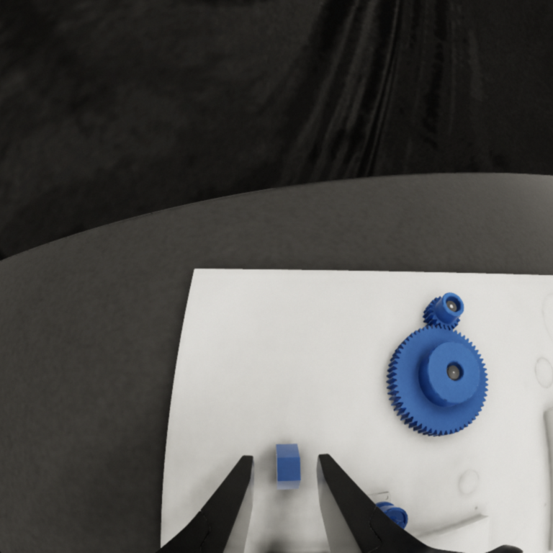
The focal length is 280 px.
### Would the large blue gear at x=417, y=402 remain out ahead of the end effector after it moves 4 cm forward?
No.

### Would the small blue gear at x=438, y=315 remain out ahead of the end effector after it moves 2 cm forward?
Yes.

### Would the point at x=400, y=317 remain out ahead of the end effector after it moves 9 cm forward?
No.

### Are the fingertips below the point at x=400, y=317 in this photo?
Yes.

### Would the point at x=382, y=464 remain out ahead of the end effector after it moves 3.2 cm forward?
No.

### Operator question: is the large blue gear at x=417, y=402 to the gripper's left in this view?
No.

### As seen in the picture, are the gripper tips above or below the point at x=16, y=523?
Above.

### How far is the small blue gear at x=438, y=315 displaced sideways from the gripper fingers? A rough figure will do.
4 in to the right.

